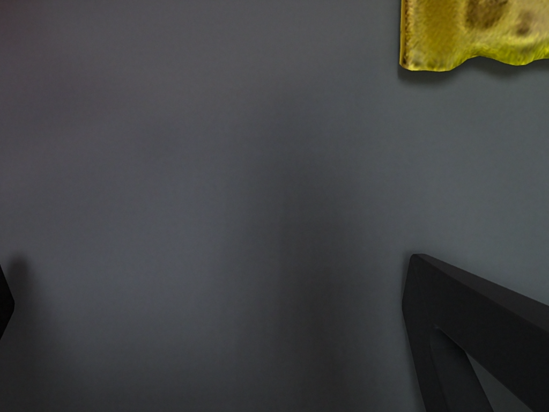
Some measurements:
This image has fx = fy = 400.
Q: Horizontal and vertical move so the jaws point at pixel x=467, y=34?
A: 0.056 meters to the right, 0.045 meters up
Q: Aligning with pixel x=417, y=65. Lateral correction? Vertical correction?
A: 0.045 meters to the right, 0.039 meters up
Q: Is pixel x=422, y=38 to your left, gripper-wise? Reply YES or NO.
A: NO
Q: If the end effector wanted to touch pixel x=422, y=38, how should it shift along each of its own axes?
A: 0.046 meters to the right, 0.044 meters up, 0.026 meters forward
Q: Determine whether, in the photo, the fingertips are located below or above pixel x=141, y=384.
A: above
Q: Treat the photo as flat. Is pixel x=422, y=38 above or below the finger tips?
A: above
